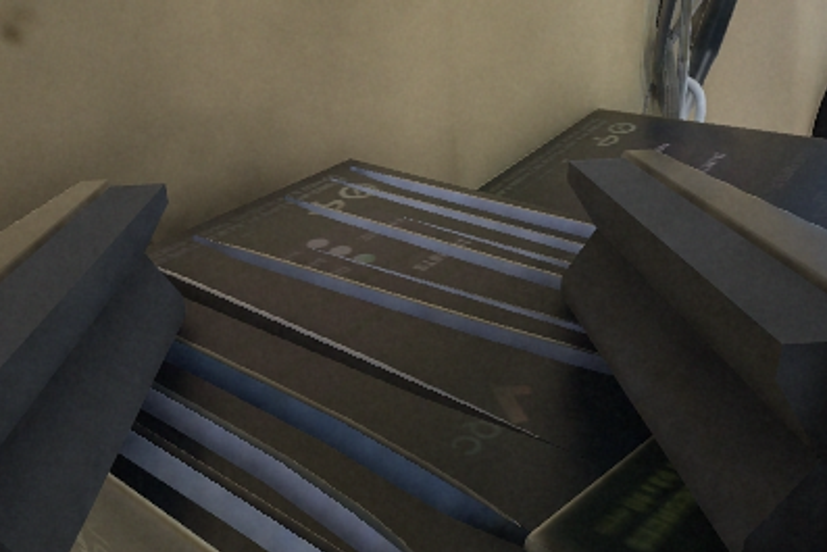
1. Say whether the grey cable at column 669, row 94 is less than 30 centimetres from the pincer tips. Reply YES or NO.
YES
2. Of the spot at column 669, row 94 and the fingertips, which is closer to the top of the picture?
the spot at column 669, row 94
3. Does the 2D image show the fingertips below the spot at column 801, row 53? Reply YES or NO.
YES
